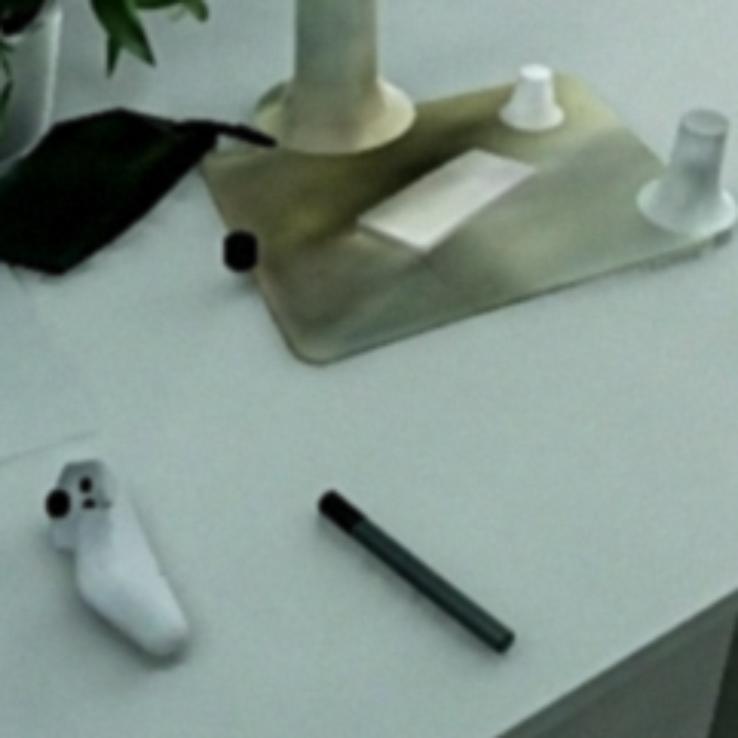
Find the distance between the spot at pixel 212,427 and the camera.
Approx. 1.13 metres.
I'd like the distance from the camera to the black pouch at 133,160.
Approx. 1.28 metres.
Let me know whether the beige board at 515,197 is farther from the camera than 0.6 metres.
Yes.
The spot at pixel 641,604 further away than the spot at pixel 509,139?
No.
